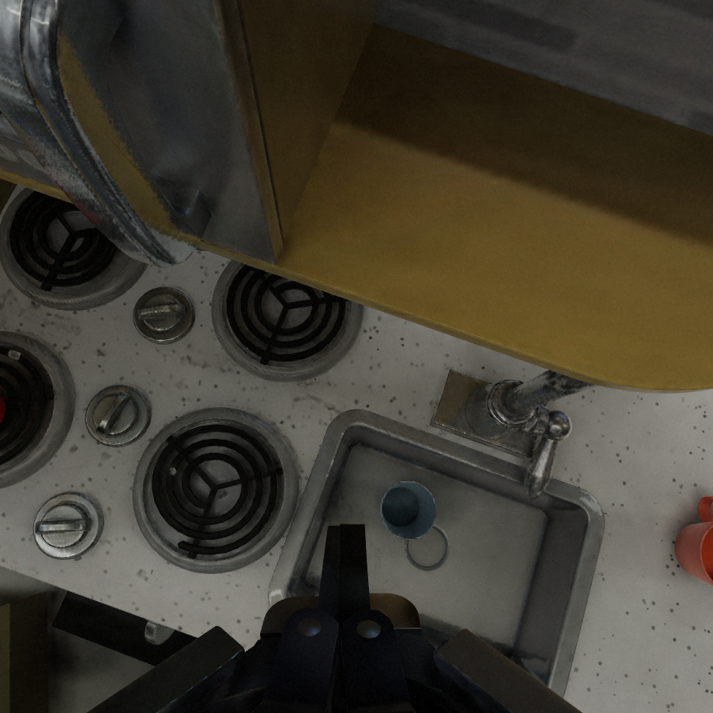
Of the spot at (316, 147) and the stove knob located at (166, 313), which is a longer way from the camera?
the stove knob located at (166, 313)
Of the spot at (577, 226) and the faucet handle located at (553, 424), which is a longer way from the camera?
the faucet handle located at (553, 424)
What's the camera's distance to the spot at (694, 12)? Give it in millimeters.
206 millimeters
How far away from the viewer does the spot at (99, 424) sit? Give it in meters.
0.425 meters
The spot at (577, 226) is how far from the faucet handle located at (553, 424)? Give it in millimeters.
214 millimeters
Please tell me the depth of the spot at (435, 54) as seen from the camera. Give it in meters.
0.254 meters
